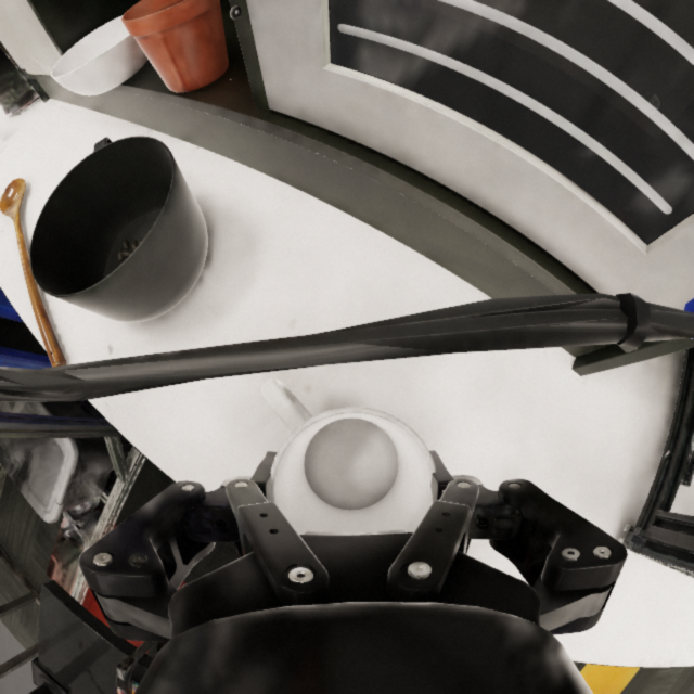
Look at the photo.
Query: Tell me the distance from the viewpoint to the white bowl at (116, 59). Use centimetres. Roughly is fine. Format: JSON
Result: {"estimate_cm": 17}
Query: The spot at pixel (115, 643) vs the orange cup at (185, 53): how much deeper into the scene is the first? Use centimetres. Roughly is fine. Format: JSON
Result: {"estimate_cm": 8}
Query: what is the distance from camera to the brown wooden spoon at (11, 209) minus the distance to the black container at (127, 178)
Use centimetres. Roughly is fine. Format: JSON
Result: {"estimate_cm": 5}
